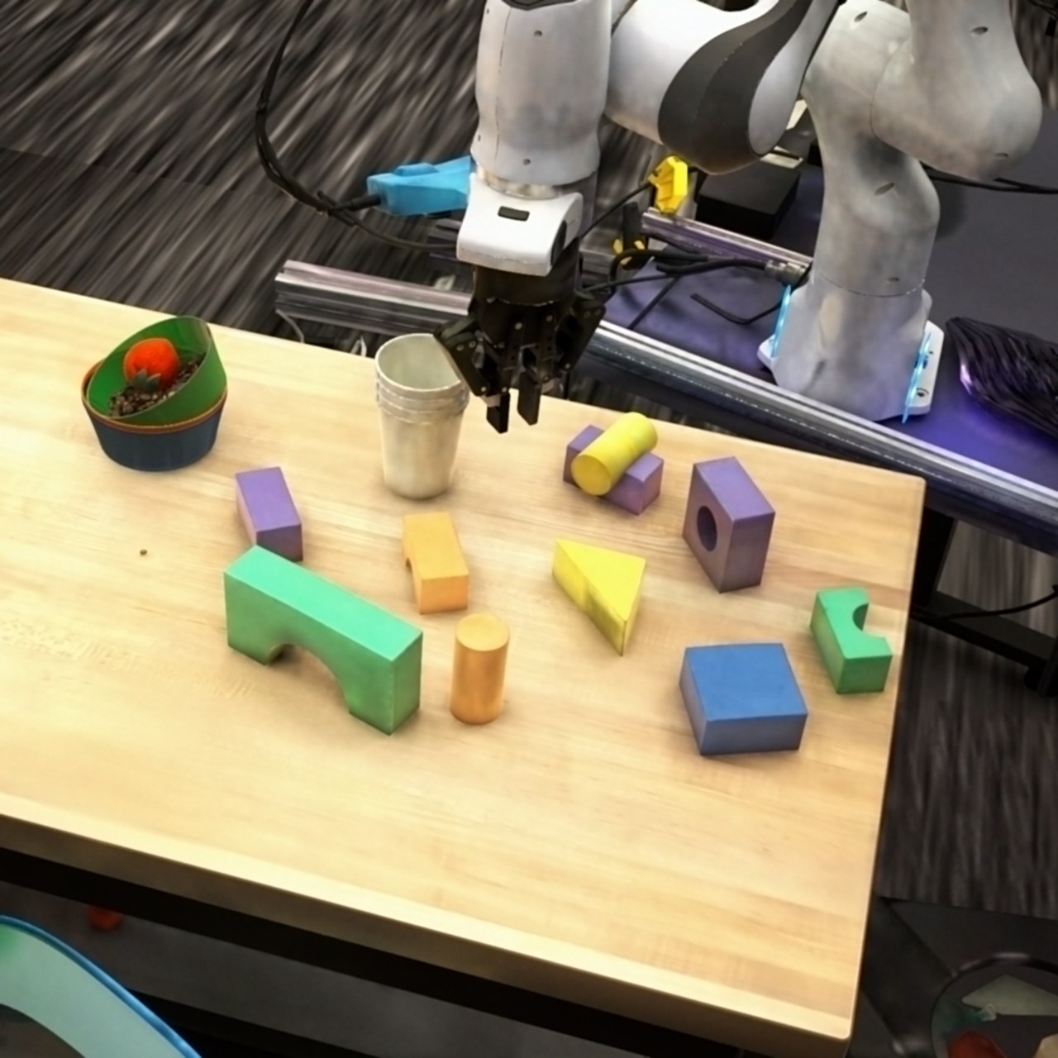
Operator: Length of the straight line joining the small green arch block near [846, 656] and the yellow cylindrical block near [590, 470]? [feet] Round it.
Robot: 1 ft
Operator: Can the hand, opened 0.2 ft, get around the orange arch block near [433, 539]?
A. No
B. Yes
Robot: B
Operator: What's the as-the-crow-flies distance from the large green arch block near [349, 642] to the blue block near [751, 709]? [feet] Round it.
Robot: 1 ft
